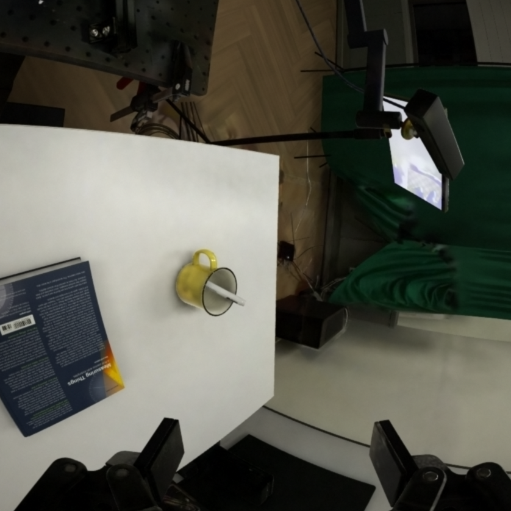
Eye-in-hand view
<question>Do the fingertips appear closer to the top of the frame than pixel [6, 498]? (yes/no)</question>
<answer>Yes.</answer>
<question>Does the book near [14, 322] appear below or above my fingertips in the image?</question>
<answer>In the image, the book near [14, 322] is above the fingertips.</answer>
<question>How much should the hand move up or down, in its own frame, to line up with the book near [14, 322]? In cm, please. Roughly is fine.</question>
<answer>Move 3 cm down.</answer>
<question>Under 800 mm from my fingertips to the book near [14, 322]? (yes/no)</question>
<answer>yes</answer>
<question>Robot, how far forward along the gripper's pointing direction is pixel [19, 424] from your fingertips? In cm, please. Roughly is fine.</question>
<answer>Pixel [19, 424]: 13 cm.</answer>
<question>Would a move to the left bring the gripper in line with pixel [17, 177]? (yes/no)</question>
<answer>yes</answer>
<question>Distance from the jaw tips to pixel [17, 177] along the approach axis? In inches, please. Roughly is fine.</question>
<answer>Around 7 in forward.</answer>
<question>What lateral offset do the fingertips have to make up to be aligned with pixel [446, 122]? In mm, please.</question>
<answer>188 mm to the right, more or less.</answer>
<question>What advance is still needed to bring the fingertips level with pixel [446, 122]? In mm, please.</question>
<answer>Approx. 167 mm.</answer>
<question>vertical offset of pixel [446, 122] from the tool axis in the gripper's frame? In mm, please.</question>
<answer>Shift 216 mm up.</answer>
